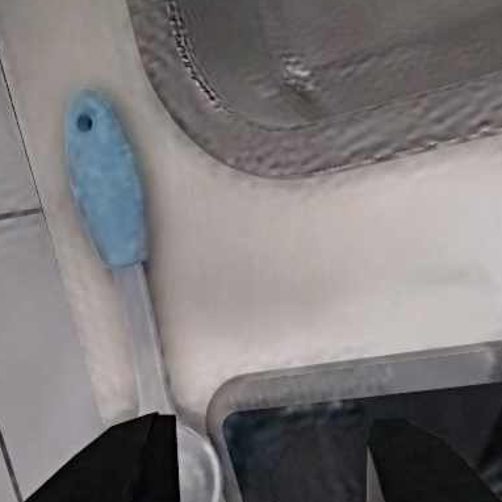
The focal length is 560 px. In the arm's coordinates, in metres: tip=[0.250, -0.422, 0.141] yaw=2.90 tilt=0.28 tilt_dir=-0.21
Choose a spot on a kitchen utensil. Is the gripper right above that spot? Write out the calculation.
Kitchen utensil: at (108, 187)
Going straight down, the gripper lands at: (341, 359)
Offset right in the picture ≈ -0.064 m
Offset up in the picture ≈ 0.045 m
Picture right, in the arm's axes = (cos(yaw), sin(yaw)) = (cos(2.90), sin(2.90)) = (-0.971, 0.239)
Picture up, in the arm's axes = (-sin(yaw), cos(yaw)) = (-0.239, -0.971)
Move = offset right × picture right + offset up × picture up = -0.064 × (-0.971, 0.239) + 0.045 × (-0.239, -0.971) = (0.051, -0.059) m
New position = tip + move = (0.250, -0.422) + (0.051, -0.059) = (0.301, -0.481) m
Distance to move = √(0.051² + (-0.059)²) = 0.078 m
Lined up (within 0.02 m)? 0.078 ≥ 0.02, so no
